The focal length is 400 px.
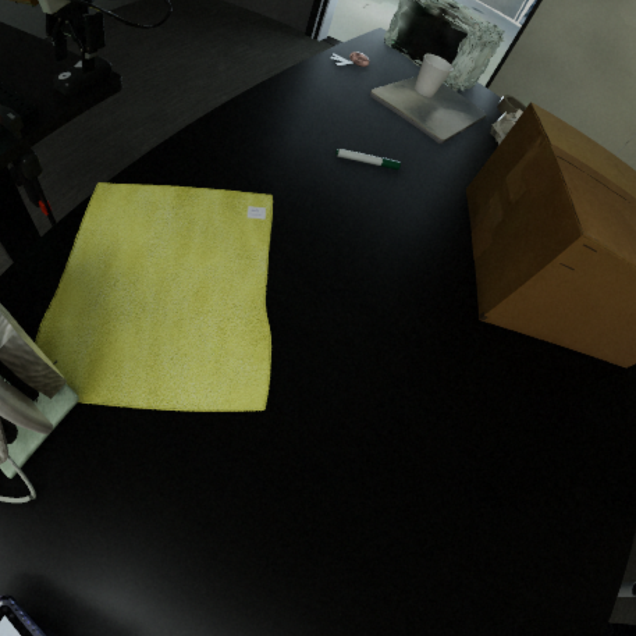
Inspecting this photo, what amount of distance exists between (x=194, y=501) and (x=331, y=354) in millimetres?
272

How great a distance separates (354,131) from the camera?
2.618 feet

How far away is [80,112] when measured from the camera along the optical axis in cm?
51.6

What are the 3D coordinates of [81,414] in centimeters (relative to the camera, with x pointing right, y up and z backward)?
(-29.9, -12.2, -43.3)

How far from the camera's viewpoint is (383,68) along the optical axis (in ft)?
3.221

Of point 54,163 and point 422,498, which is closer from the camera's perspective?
point 422,498

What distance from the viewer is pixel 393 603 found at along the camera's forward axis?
42.4 cm

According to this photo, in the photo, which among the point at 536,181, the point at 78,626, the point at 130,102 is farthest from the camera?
the point at 130,102

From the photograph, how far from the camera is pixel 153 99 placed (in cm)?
175.1

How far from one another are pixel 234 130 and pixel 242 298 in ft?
1.246

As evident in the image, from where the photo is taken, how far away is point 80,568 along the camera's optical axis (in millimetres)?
350

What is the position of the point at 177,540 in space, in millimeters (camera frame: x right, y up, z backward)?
(-164, -265, -401)

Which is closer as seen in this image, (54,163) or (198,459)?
(198,459)

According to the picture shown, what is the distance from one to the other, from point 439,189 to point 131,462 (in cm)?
74.4

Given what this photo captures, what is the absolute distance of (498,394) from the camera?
0.601m

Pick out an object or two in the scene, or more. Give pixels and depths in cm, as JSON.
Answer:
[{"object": "boxy hollow container", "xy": [458, 36], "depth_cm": 88.8}, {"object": "yellow cloth", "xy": [199, 292], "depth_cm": 54.6}, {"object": "brown cardboard box", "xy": [562, 198], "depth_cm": 47.7}]

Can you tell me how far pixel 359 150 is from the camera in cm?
77.1

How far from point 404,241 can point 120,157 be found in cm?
145.5
